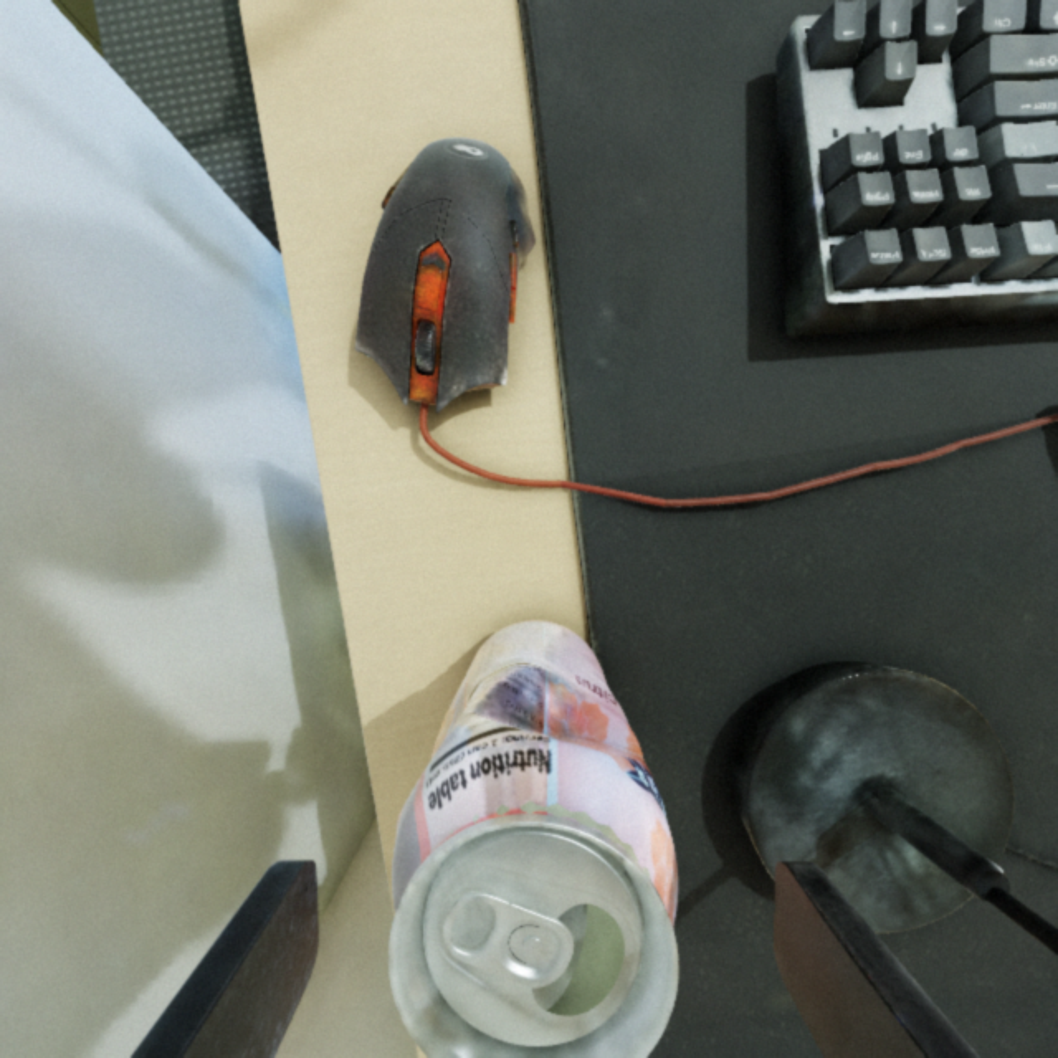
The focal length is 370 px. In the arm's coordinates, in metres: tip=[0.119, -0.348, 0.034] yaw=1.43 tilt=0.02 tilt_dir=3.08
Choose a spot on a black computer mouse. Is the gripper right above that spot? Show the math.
Black computer mouse: at (478, 237)
Where the gripper would land: (535, 669)
Error right in the picture ~ -0.025 m
Error up in the picture ~ 0.187 m
Picture right, in the arm's axes = (cos(yaw), sin(yaw)) = (cos(1.43), sin(1.43)) = (0.140, 0.990)
Picture up, in the arm's axes = (-sin(yaw), cos(yaw)) = (-0.990, 0.140)
Move = error right * picture right + error up * picture up = -0.025 * (0.140, 0.990) + 0.187 * (-0.990, 0.140) = (-0.189, 0.001) m
New position = tip + move = (0.119, -0.348) + (-0.189, 0.001) = (-0.070, -0.347) m
Length of the move = sqrt((-0.189)**2 + 0.001**2) = 0.189 m
Lined up (within 0.02 m)? 0.189 >= 0.02, so no
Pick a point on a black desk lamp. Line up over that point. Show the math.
Black desk lamp: at (835, 748)
Where the gripper would land: (535, 669)
Error right in the picture ~ 0.133 m
Error up in the picture ~ -0.030 m
Picture right, in the arm's axes = (cos(yaw), sin(yaw)) = (cos(1.43), sin(1.43)) = (0.140, 0.990)
Picture up, in the arm's axes = (-sin(yaw), cos(yaw)) = (-0.990, 0.140)
Move = error right * picture right + error up * picture up = 0.133 * (0.140, 0.990) + (-0.030) * (-0.990, 0.140) = (0.048, 0.127) m
New position = tip + move = (0.119, -0.348) + (0.048, 0.127) = (0.167, -0.221) m
Length of the move = sqrt(0.048**2 + 0.127**2) = 0.136 m
Lined up already (within 0.02 m)? 0.136 >= 0.02, so no
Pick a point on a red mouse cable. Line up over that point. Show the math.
Red mouse cable: at (888, 463)
Where the gripper would land: (535, 669)
Error right in the picture ~ 0.166 m
Error up in the picture ~ 0.099 m
Picture right, in the arm's axes = (cos(yaw), sin(yaw)) = (cos(1.43), sin(1.43)) = (0.140, 0.990)
Picture up, in the arm's axes = (-sin(yaw), cos(yaw)) = (-0.990, 0.140)
Move = error right * picture right + error up * picture up = 0.166 * (0.140, 0.990) + 0.099 * (-0.990, 0.140) = (-0.075, 0.178) m
New position = tip + move = (0.119, -0.348) + (-0.075, 0.178) = (0.044, -0.170) m
Length of the move = sqrt((-0.075)**2 + 0.178**2) = 0.193 m
Lined up already (within 0.02 m)? 0.193 >= 0.02, so no
